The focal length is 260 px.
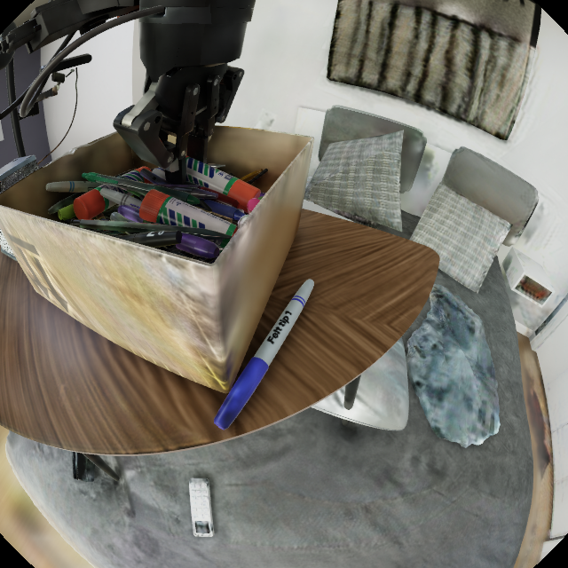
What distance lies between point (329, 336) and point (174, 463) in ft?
1.771

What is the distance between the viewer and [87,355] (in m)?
0.150

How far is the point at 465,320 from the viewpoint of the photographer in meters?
0.820

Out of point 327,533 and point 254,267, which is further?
point 327,533

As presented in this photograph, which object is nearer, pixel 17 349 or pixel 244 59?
pixel 17 349

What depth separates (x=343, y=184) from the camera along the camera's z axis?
1.129 m

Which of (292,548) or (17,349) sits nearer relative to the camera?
(17,349)

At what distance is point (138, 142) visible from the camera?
0.137 metres

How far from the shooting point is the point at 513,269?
49.17 inches

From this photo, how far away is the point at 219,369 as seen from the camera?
12.3cm

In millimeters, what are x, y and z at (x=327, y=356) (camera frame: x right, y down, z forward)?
(31, 51, 177)

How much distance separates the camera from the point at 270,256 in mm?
161

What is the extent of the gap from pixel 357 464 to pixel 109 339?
1.966 ft

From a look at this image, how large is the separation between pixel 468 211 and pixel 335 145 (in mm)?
781

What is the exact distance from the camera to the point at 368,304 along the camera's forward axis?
217 millimetres

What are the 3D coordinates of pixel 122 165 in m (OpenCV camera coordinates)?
(-0.202, -0.148, 0.258)

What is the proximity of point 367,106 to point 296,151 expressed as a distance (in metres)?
1.589
